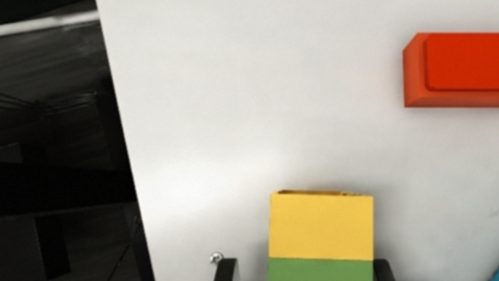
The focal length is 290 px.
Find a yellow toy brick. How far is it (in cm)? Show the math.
Position in the image: (340, 234)
Endpoints: (269, 223), (373, 226)
Size in the image = sqrt((373 - 269)^2 + (226 - 223)^2) = 104 px
Actual size: about 3.2 cm
Distance from the camera = focal length * actual size / size in the image = 290 * 3.2 / 104 = 8.9 cm
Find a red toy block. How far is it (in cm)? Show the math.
Position in the image: (496, 76)
Endpoints: (480, 32), (480, 107)
Size in the image = 107 - 32 = 75 px
Actual size: about 3.7 cm
Distance from the camera = focal length * actual size / size in the image = 290 * 3.7 / 75 = 14.3 cm
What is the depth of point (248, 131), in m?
0.158
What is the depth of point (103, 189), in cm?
72.0
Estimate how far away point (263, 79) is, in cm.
16.0
